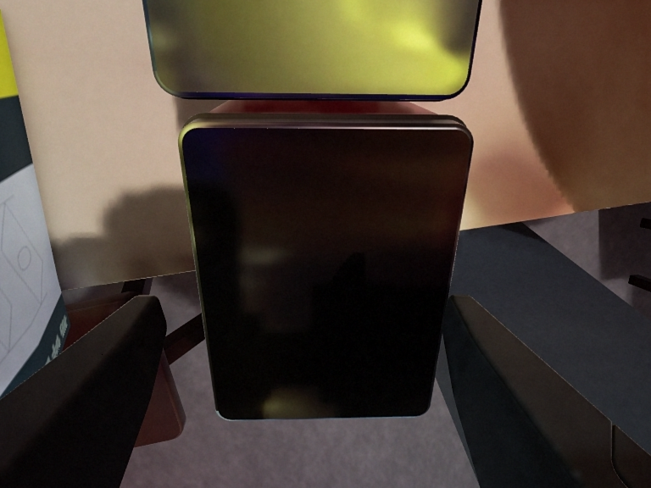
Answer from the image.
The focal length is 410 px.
In 3D, how far are the fingertips from the point at (588, 314), in mm? Number only. Answer: 334
Checking: how far is the point at (236, 177) from my camera right now, in mm? Number only. Answer: 127
Which way is the point at (236, 177) from the fingertips, left or right, and how far, in mm? Answer: 23 left
Which way, and how far, should the hand shift sideways to be centered on the point at (535, 294), in mm? Answer: 196 right
